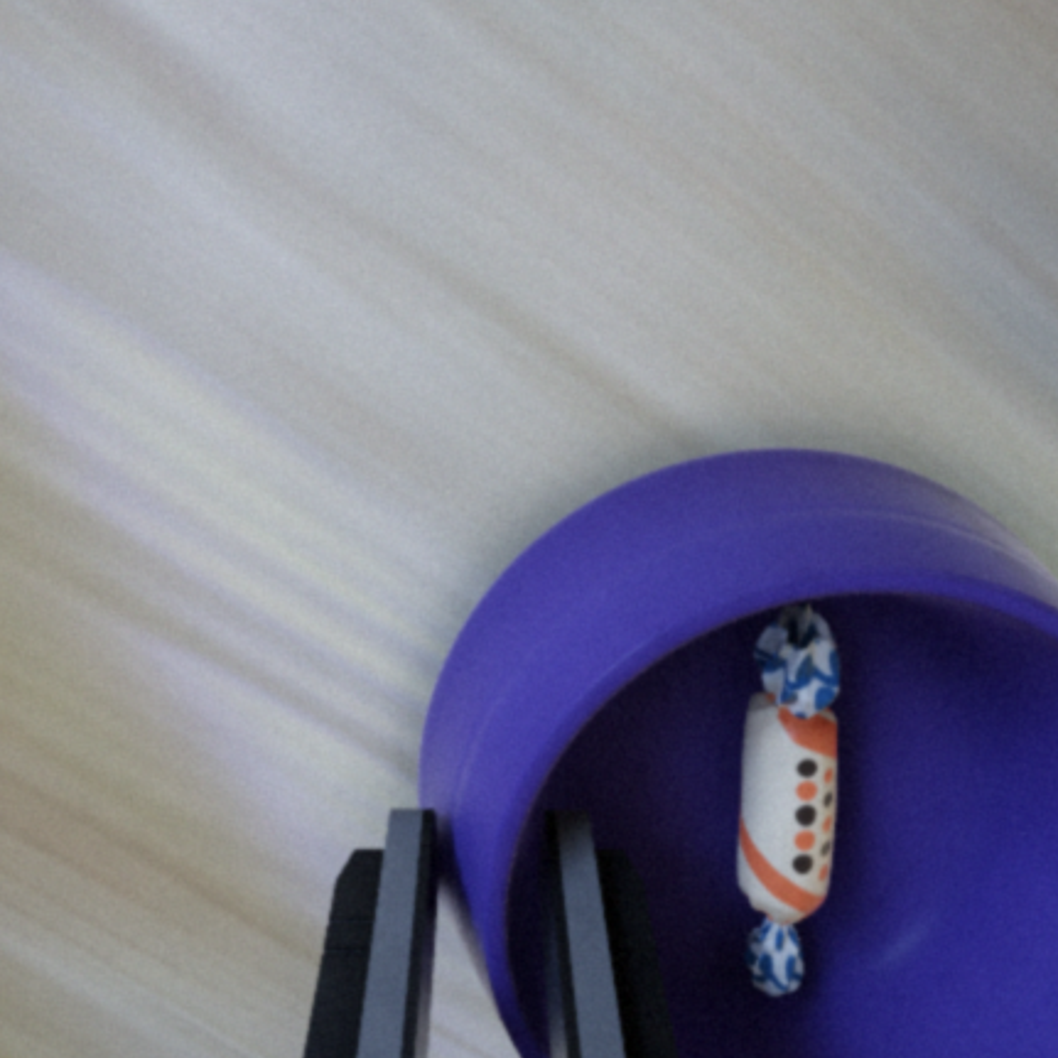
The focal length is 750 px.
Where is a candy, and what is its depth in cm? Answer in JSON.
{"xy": [796, 732], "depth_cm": 11.6}
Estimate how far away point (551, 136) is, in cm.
12.2
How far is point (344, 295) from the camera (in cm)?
12.6
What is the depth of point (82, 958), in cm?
15.1
